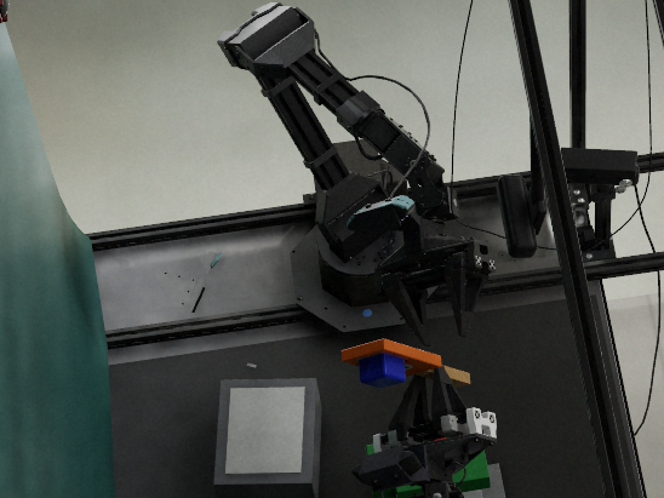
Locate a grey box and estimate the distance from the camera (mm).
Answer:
(232, 493), 3162 mm

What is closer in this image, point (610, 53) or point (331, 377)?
point (331, 377)

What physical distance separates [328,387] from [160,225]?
14.30 inches

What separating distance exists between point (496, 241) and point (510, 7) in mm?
1101

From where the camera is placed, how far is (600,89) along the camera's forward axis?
12.094 ft

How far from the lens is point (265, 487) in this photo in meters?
3.145

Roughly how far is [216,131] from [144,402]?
1.740ft

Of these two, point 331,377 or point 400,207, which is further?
point 331,377

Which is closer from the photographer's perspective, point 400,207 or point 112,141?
point 400,207

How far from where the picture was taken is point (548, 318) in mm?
3335

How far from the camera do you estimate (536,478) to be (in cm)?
319.7

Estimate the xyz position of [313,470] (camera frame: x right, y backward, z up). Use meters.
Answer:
(-0.025, -3.149, -0.291)

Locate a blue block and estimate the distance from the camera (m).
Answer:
[382, 375], 2.759 m

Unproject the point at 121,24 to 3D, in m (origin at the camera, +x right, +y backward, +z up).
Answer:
(-0.300, -3.435, 0.320)

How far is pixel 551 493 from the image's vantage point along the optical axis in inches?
125.26

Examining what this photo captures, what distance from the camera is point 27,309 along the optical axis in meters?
2.887

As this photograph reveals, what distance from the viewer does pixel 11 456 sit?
259.1 cm

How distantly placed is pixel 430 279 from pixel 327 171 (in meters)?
0.360

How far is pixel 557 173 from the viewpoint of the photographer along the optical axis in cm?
222.1
